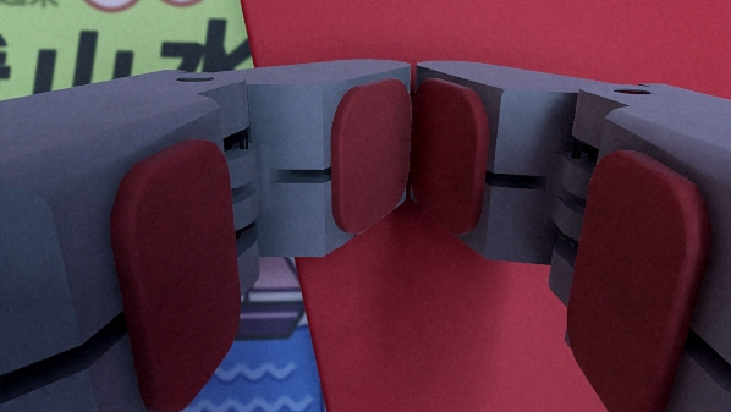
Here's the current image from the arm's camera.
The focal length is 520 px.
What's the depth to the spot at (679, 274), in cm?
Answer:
4.9 cm
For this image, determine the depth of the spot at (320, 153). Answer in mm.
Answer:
96 mm
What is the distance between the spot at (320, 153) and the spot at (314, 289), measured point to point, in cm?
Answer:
5.9 cm
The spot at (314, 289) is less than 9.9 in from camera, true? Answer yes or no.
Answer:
yes
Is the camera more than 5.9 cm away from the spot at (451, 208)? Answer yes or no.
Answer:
yes
